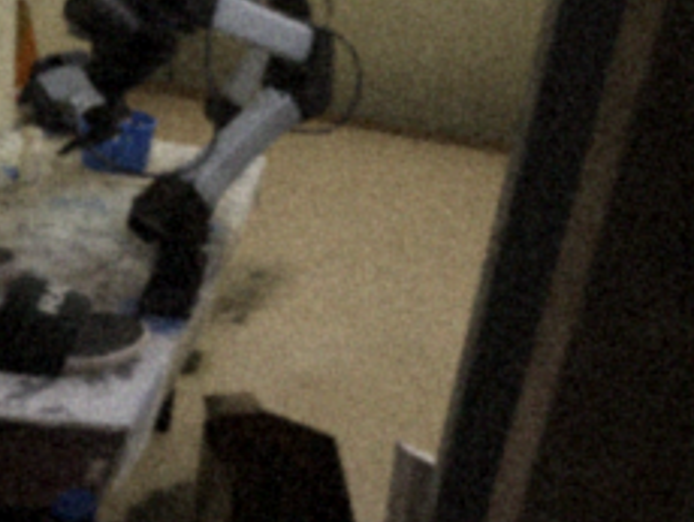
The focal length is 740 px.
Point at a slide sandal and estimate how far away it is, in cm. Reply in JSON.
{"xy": [4, 342], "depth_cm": 79.0}
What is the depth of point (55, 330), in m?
0.800
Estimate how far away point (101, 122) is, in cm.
90.7
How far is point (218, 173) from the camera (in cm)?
101.0
